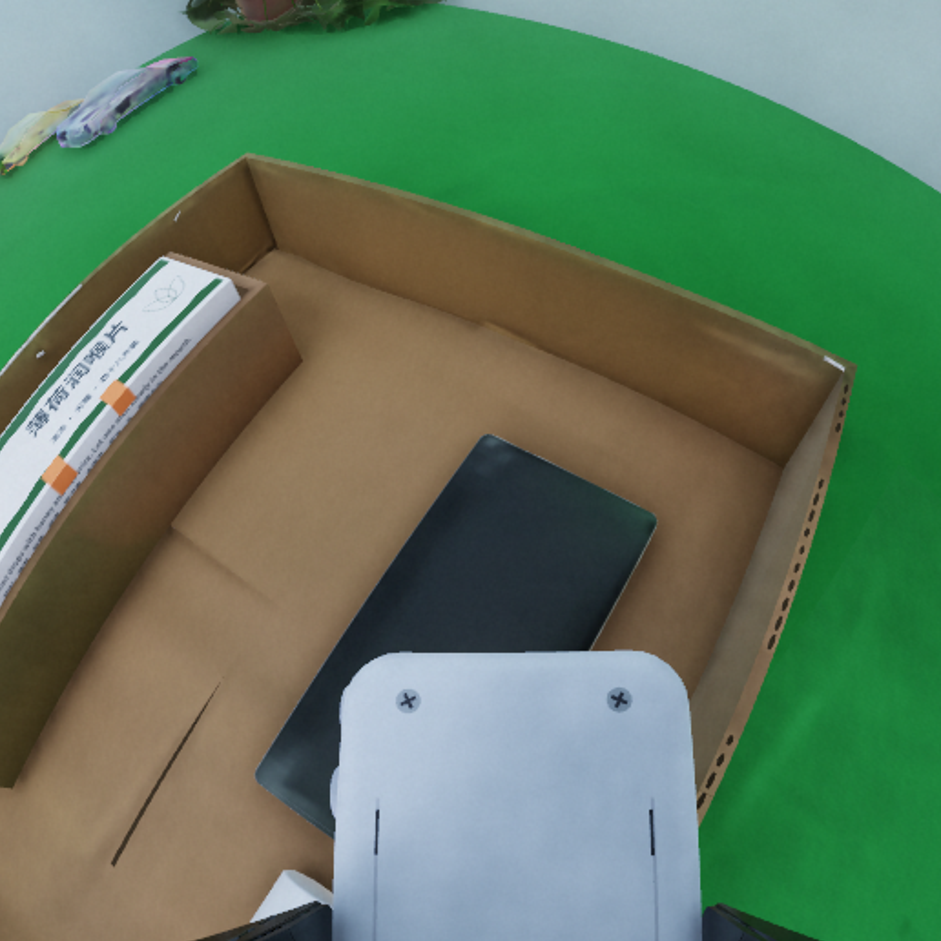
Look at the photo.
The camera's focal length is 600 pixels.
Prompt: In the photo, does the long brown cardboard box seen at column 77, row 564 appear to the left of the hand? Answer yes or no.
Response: yes

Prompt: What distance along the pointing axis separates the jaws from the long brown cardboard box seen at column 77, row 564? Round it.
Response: about 12 cm

